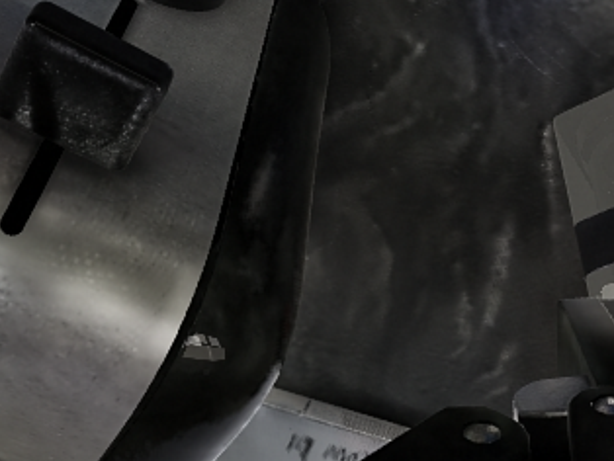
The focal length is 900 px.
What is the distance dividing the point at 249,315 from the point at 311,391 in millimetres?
285

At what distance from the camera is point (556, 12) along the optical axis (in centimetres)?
33.1

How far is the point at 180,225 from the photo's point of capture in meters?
0.207

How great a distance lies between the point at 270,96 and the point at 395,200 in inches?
5.73

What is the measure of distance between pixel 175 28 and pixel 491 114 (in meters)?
0.155

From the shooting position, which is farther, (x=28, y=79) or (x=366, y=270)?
(x=366, y=270)

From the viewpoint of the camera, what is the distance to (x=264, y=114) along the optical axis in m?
0.254

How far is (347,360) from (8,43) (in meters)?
0.288

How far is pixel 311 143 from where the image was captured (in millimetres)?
274

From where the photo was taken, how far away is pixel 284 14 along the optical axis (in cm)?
29.7

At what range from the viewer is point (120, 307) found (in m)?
0.195

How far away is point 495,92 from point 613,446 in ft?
0.857

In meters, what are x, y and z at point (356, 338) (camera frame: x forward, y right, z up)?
(0.456, 0.025, -0.054)

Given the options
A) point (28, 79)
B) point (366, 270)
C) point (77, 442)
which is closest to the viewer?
point (28, 79)

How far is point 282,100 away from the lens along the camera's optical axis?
0.867ft

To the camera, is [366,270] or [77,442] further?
[366,270]

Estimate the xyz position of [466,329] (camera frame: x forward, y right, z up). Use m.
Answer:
(0.445, 0.079, -0.048)

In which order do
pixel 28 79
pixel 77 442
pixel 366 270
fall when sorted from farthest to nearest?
1. pixel 366 270
2. pixel 77 442
3. pixel 28 79

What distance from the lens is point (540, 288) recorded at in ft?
1.388

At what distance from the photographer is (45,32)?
7.12 inches

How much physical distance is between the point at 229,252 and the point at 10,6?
0.085m

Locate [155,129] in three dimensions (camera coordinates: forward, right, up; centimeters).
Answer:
(22.4, -3.7, 2.5)
